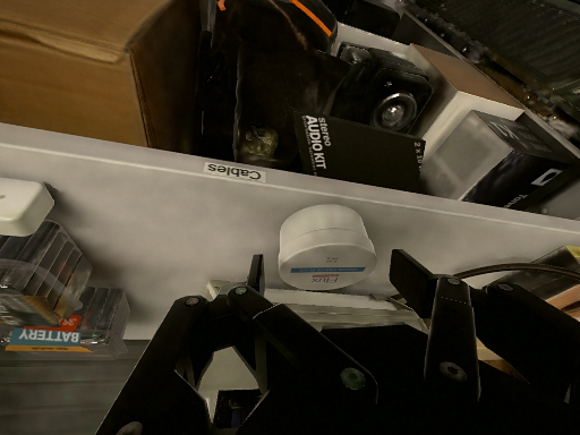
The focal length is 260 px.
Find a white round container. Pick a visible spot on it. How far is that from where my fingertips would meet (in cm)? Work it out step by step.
Where the fingertips would meet: pixel (325, 259), depth ~ 16.4 cm
White round container: pixel (327, 216), depth ~ 15.6 cm
Forward = object depth - fingertip depth = 15.6 - 16.4 = -0.8 cm
Right of the fingertips ~ 0.1 cm
Down from the fingertips ~ -2.7 cm
Distance = sqrt(forward**2 + right**2 + down**2) = sqrt((-0.8)**2 + 0.1**2 + (-2.7)**2) = 2.8 cm
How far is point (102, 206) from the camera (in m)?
0.154
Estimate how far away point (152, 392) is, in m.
0.063
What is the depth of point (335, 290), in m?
0.279
